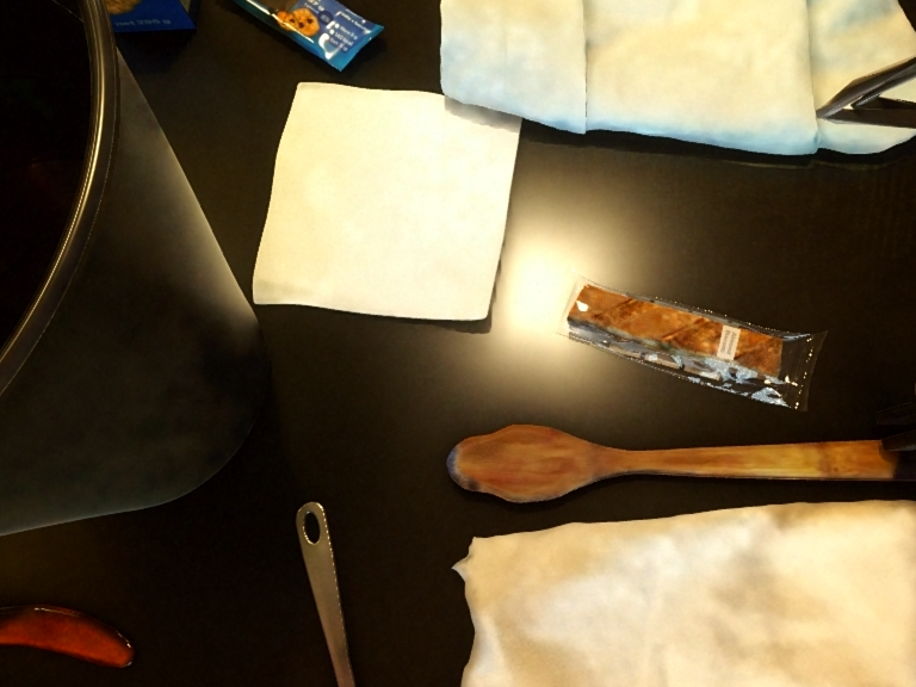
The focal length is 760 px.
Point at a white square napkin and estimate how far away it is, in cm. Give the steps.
Position in the image: (347, 186)
Endpoints: (272, 187), (505, 223)
Apparent size = sqrt((505 - 272)^2 + (223 - 187)^2) = 236 px
Actual size: about 16.3 cm
Distance from the camera = focal length * actual size / apparent size = 760 * 16.3 / 236 = 52.5 cm
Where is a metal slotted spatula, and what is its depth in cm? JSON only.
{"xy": [328, 588], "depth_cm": 43.8}
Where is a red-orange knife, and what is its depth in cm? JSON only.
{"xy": [107, 643], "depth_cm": 44.4}
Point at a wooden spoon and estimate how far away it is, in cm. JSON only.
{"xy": [545, 463], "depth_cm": 44.2}
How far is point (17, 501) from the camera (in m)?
0.275
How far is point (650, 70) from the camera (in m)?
0.492
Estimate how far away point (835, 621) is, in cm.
39.5
